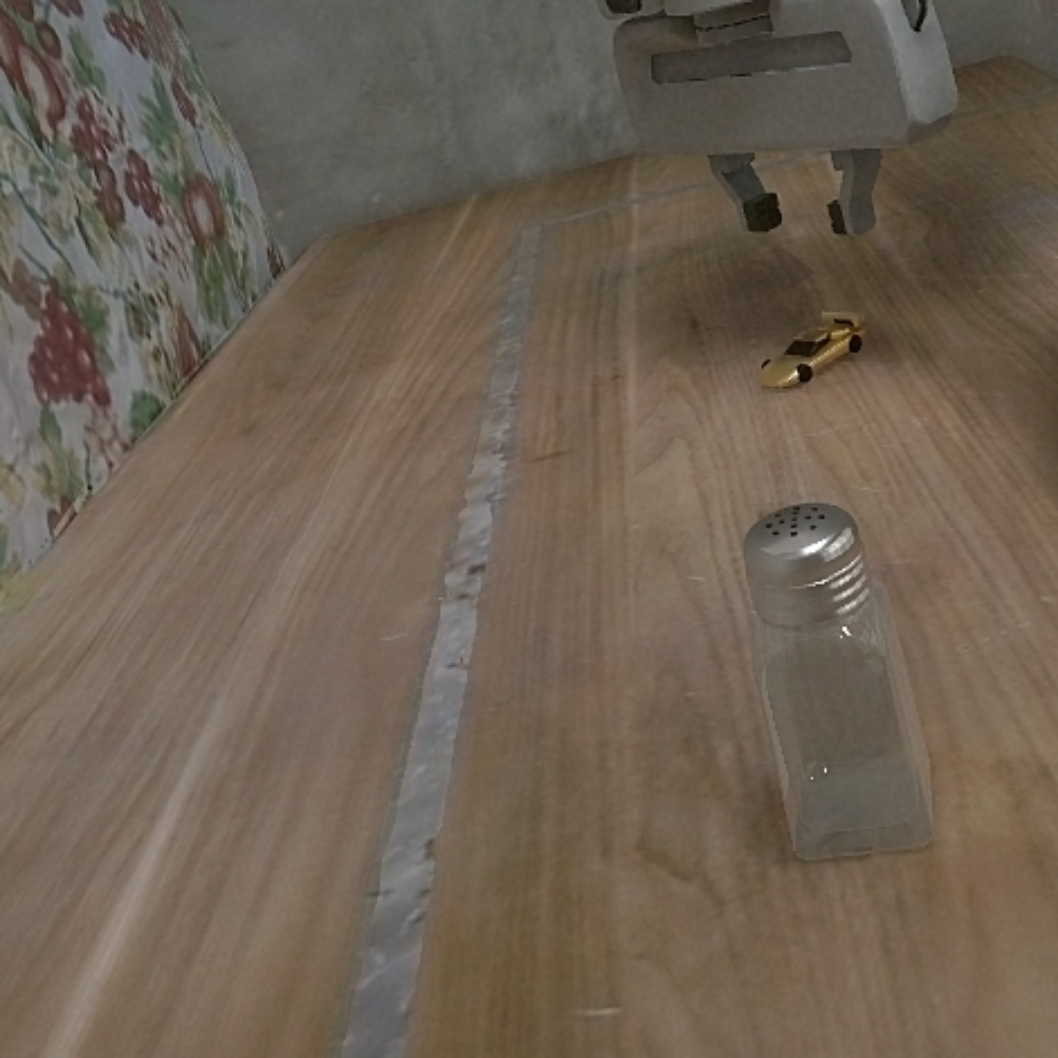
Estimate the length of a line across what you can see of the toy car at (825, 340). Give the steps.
True size ≈ 6.8 cm
Edge pixels: (760, 381), (864, 317)
Size in the image = sqrt((864 - 760)^2 + (381 - 317)^2) = 122 px
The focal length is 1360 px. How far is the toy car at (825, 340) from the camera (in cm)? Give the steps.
Depth = focal length * true size / size in the image = 1360 * 6.8 / 122 = 75.8 cm
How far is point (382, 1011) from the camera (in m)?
0.38
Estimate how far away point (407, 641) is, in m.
0.57
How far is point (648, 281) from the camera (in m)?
0.96
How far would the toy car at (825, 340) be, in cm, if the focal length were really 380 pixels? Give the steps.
Depth = focal length * true size / size in the image = 380 * 6.8 / 122 = 21.2 cm
